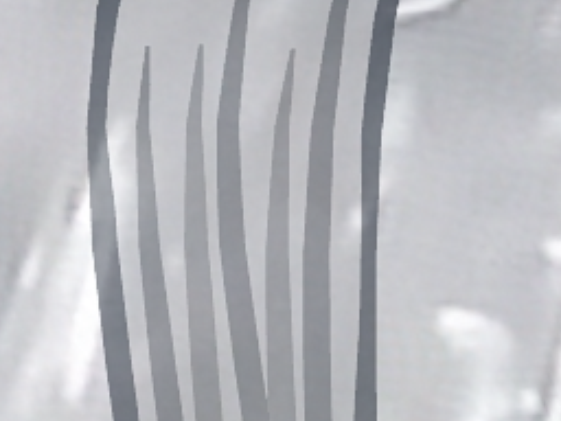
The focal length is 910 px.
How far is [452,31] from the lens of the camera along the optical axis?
0.111m

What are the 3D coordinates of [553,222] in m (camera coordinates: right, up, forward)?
(0.031, -0.001, 0.105)

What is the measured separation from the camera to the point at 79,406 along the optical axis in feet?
0.332

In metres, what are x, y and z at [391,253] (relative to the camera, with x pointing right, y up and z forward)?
(0.012, -0.005, 0.103)

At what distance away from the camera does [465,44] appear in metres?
0.110

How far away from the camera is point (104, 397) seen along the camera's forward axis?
3.99 inches

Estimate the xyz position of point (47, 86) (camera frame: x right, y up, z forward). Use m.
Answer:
(-0.028, 0.015, 0.108)

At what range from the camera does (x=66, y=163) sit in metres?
0.106

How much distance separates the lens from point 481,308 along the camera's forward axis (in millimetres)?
103

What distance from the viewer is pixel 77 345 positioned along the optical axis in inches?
4.02

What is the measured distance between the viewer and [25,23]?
112mm

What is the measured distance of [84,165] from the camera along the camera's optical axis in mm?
105
